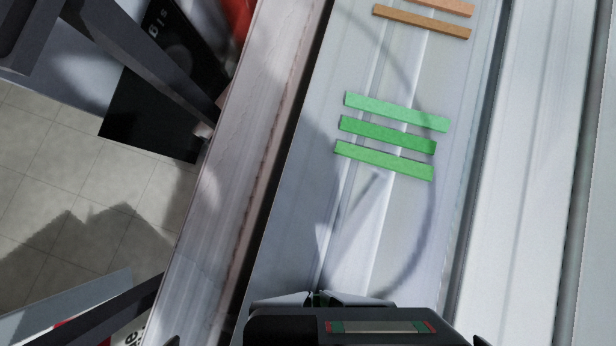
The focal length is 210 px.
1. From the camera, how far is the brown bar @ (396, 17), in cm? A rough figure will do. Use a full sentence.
The brown bar @ (396, 17) sits 17 centimeters from the camera.
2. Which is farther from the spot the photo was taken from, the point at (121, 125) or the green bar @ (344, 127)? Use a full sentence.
For the point at (121, 125) versus the green bar @ (344, 127), the deeper object is the point at (121, 125).
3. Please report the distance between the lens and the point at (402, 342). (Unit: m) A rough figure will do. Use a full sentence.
The camera sees the point at (402, 342) at a depth of 0.06 meters.
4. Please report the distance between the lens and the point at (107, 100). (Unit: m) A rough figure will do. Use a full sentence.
The depth of the point at (107, 100) is 0.70 meters.
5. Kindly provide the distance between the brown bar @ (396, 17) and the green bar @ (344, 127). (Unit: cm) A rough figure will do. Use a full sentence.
The Euclidean distance from the brown bar @ (396, 17) to the green bar @ (344, 127) measures 11 centimeters.
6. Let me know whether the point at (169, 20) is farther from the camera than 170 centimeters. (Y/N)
N.
